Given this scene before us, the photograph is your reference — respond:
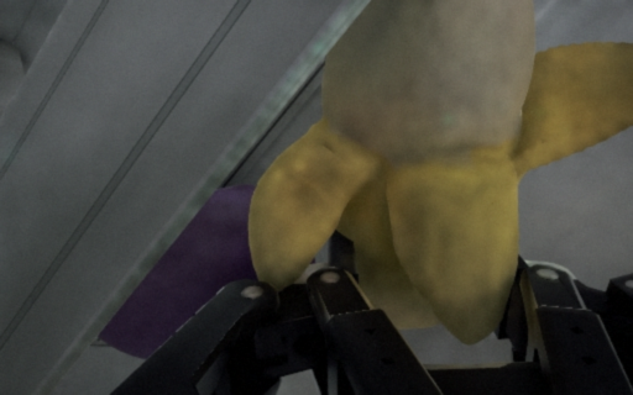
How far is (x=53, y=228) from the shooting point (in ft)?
0.372

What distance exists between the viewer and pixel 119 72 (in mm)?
110

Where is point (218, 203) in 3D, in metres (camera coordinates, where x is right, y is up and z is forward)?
(-0.033, -0.002, 0.175)

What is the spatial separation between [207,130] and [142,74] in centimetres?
2.8

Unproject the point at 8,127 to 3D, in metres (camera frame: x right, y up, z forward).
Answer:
(-0.087, 0.020, 0.149)

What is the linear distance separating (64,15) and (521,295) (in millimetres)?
137

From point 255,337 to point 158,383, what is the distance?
0.098 ft

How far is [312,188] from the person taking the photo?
0.134 m

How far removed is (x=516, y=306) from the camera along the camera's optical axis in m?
0.131

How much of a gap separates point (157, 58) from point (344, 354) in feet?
0.215

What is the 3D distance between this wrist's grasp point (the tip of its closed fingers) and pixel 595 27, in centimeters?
11.8

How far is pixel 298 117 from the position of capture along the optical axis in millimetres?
198

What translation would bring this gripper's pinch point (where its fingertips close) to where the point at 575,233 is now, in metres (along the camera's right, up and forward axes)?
(0.065, 0.002, 0.019)

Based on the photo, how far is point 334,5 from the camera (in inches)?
2.81

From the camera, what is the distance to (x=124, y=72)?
108mm

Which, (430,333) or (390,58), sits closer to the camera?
(390,58)

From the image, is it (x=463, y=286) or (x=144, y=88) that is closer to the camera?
(x=144, y=88)

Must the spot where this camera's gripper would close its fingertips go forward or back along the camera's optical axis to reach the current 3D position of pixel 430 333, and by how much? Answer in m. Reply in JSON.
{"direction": "forward", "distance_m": 0.047}

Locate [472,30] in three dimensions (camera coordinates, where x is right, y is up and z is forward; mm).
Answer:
(31, 33, 105)

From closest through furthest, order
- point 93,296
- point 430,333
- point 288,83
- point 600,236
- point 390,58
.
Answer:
point 288,83 → point 93,296 → point 390,58 → point 600,236 → point 430,333

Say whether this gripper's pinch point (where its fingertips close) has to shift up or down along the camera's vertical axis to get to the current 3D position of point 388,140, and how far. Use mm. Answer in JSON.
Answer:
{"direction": "up", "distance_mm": 30}

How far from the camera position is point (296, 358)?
0.125 meters

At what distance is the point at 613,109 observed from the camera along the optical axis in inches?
4.89

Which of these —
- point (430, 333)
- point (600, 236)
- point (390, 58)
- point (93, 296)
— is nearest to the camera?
point (93, 296)

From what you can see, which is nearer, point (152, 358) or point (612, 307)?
point (152, 358)

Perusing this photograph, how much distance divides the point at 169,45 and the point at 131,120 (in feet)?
0.053

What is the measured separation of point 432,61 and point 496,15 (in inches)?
0.59
